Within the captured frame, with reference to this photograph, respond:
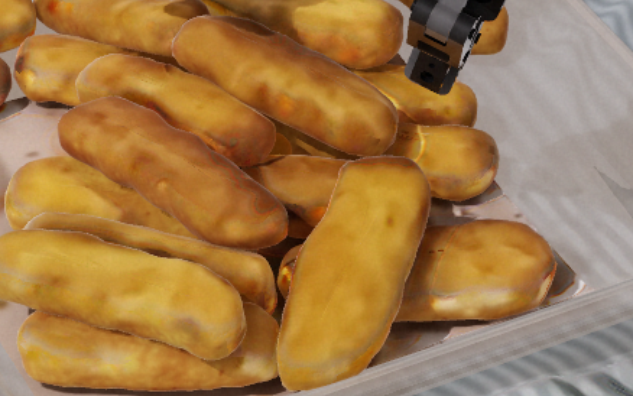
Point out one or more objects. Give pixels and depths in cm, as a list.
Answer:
- fried stick (273,80): 102.4 cm

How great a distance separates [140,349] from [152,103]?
138mm

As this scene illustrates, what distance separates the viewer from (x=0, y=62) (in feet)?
3.560

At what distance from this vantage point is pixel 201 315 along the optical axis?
92.6 centimetres

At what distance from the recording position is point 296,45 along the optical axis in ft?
3.460

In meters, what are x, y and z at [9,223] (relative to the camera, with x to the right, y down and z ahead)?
(-0.138, 0.011, 1.017)

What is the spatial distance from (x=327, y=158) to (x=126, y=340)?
14.6 centimetres

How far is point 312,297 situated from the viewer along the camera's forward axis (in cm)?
95.6

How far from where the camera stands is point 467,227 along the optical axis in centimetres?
100.6

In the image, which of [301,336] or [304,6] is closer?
[301,336]

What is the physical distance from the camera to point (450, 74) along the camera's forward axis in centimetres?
98.3

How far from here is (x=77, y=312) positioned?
946mm

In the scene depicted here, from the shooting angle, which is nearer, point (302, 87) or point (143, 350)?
point (143, 350)

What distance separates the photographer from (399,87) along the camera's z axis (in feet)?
3.521

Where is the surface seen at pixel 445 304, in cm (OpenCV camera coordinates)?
(5.6, 4.6, 98.2)

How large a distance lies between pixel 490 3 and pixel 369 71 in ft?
0.508

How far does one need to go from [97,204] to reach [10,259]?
0.066 metres

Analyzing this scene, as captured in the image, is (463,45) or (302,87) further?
(302,87)
